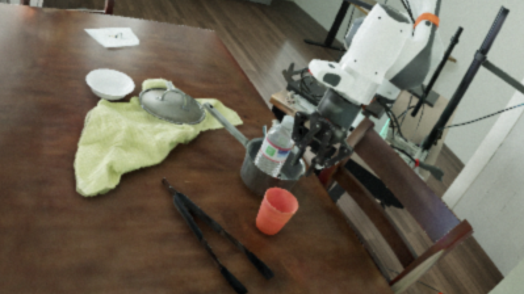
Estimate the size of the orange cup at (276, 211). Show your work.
Actual span: about 10.3 cm
Endpoints: (268, 234), (285, 190)
Span in pixels = sqrt((285 - 268)^2 + (234 - 190)^2) = 47 px
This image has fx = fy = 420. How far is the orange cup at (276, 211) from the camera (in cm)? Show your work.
Depth = focal length * actual span / span in pixels = 420 * 10.3 / 47 = 92.0 cm
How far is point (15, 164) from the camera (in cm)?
81.9
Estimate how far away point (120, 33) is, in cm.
146.7
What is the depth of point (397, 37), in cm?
67.4
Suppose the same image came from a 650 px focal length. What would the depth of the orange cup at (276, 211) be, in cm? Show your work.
Depth = focal length * actual span / span in pixels = 650 * 10.3 / 47 = 142.4 cm
